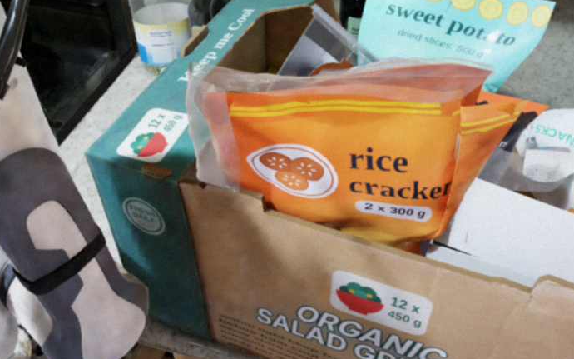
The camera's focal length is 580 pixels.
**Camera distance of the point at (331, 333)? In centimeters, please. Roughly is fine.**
61 centimetres.

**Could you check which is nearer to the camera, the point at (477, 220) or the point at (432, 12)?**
The point at (477, 220).

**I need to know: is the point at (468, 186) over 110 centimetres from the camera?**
Nope.

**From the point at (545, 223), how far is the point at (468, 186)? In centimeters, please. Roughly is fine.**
7 centimetres.

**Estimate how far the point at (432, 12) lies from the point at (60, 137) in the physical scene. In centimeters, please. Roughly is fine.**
64 centimetres.

